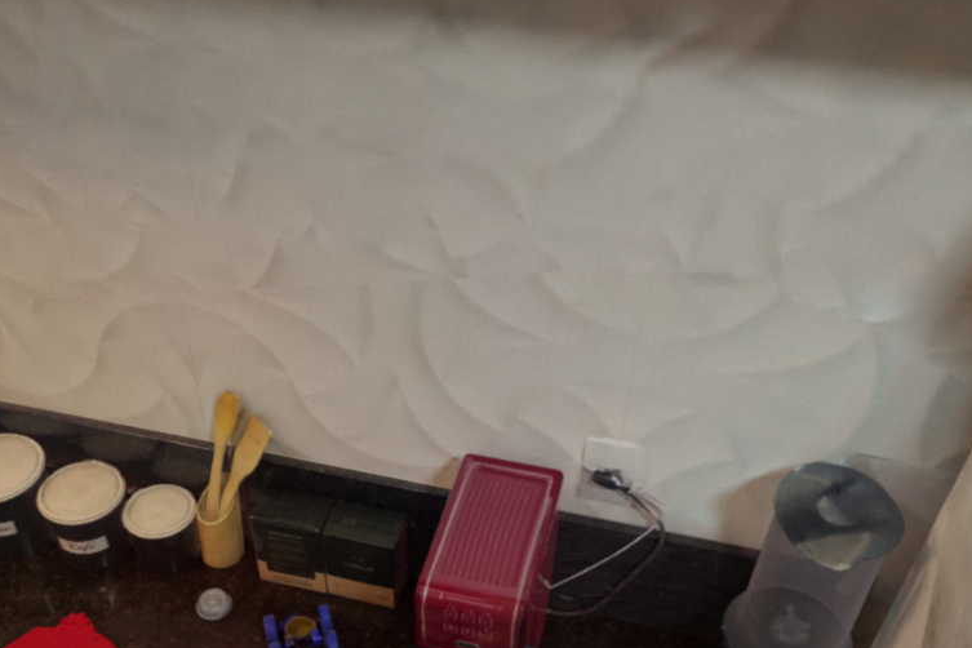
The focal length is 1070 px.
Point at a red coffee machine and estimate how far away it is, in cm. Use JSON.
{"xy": [495, 572], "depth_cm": 128.2}
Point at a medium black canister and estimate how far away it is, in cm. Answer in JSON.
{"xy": [9, 541], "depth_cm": 165.2}
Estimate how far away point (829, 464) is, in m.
1.288
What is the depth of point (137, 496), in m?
1.652
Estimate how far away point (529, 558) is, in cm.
129.8
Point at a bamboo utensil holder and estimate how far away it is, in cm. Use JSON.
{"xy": [214, 544], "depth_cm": 164.1}
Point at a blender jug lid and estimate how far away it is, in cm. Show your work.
Location: (813, 497)
Opposite edges: (792, 469), (880, 557)
Size in pixels = √((880 − 792)² + (557 − 469)²) = 124 px
Real size ≈ 14.8 cm
Depth = focal length × real size / size in pixels = 1070 × 14.8 / 124 = 127.7 cm
